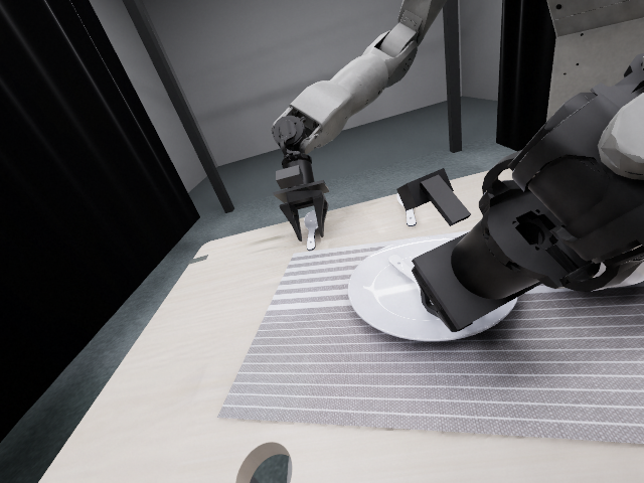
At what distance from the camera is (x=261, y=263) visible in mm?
556

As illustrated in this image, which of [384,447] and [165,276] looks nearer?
[384,447]

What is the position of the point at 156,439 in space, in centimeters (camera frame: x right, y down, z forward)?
(-17.4, 20.8, 30.1)

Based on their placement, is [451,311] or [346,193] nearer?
[451,311]

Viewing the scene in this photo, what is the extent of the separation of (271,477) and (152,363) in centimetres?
63.4

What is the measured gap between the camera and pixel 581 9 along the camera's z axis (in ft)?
1.51

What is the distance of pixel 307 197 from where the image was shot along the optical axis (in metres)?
0.55

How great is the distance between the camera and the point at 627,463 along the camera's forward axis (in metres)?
0.19

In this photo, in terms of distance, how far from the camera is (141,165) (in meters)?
1.70

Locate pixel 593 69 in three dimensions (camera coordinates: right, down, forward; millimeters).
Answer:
(473, -299, 500)

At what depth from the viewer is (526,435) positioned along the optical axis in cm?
21.9

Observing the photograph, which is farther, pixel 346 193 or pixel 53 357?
pixel 346 193

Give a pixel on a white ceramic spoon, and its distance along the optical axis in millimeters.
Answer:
(309,224), 628 millimeters

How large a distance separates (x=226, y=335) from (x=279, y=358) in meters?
0.10

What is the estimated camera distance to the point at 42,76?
4.004ft

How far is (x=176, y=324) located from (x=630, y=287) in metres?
0.59

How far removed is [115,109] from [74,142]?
0.44 meters

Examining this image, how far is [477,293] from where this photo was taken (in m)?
0.23
